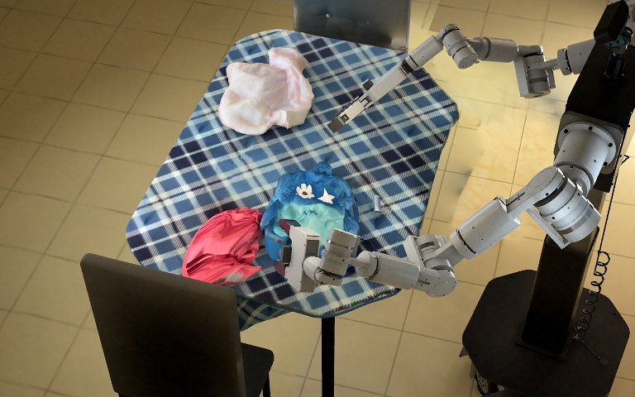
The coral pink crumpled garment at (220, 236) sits 3.02 meters from the camera.
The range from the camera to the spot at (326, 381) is 3.39 meters.
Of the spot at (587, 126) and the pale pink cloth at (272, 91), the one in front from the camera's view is the spot at (587, 126).
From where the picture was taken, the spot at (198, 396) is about 3.04 meters away.
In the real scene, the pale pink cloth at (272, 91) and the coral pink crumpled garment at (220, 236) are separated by 0.64 meters, point to point.
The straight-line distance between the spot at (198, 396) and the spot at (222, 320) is 0.42 meters.
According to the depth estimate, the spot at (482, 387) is 3.68 meters from the camera.
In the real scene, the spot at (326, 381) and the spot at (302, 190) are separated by 0.67 meters, point to point.
